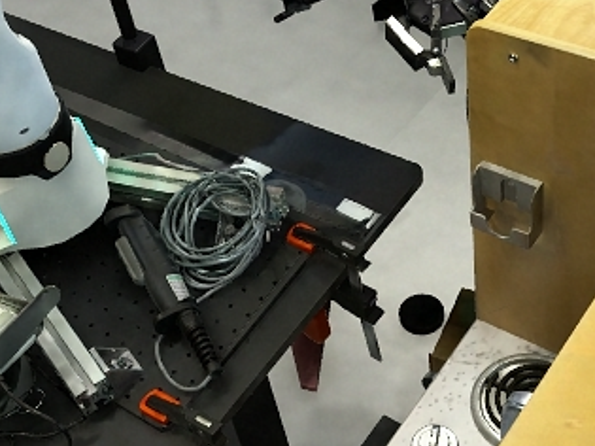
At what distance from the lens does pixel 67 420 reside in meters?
1.154

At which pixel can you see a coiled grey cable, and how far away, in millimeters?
[261,195], 1212 millimeters

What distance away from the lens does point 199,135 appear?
4.656ft

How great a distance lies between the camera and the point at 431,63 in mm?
1153

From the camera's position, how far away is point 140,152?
1415 mm

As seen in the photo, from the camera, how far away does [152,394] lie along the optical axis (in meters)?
1.135

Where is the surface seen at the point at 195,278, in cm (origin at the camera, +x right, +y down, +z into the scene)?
(-11.7, 6.4, 124.4)

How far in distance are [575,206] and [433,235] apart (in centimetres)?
108.1

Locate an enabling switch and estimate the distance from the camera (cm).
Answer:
(153, 273), 120.6 cm

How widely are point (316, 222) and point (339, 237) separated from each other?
0.084 meters

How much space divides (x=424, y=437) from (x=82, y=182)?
48.6cm

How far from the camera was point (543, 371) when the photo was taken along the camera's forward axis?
4.178 feet

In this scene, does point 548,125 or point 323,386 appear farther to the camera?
point 323,386

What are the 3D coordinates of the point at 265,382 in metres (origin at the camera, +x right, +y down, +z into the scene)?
(-0.040, 0.198, 1.346)

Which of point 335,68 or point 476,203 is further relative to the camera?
point 335,68

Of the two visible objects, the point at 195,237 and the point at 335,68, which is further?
the point at 335,68

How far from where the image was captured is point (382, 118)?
241.9 cm

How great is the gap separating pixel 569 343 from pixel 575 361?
0.056ft

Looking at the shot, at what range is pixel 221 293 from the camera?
1223 mm
